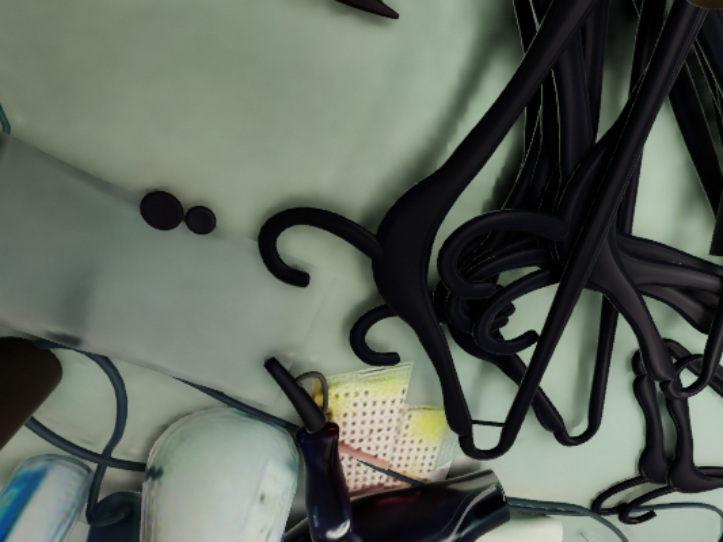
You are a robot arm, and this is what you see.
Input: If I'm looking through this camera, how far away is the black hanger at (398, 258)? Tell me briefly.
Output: Around 215 mm.
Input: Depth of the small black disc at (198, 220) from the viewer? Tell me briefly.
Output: Roughly 202 mm.
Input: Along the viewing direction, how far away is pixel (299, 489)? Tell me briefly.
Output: Maybe 340 mm.
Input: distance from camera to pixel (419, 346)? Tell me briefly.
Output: Looks like 281 mm.
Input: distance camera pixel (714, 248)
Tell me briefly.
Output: 101 mm, roughly.
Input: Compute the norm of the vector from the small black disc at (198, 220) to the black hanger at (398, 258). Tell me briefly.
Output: Straight line: 118 mm.
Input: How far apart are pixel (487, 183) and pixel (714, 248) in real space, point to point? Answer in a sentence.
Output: They're about 137 mm apart.
